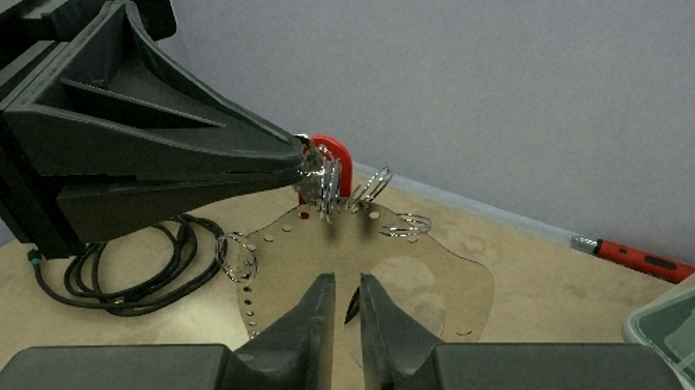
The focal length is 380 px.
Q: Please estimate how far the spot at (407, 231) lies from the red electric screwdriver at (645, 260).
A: It comes to 49.0 cm.
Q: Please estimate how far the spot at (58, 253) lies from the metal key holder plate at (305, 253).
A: It comes to 8.8 cm.
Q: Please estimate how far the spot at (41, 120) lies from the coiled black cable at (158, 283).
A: It comes to 41.7 cm.
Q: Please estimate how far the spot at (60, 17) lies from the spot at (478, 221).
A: It comes to 52.0 cm.
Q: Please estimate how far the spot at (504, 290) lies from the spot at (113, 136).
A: It comes to 45.8 cm.
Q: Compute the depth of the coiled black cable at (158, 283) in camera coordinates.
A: The coiled black cable at (158, 283) sits about 47.0 cm away.
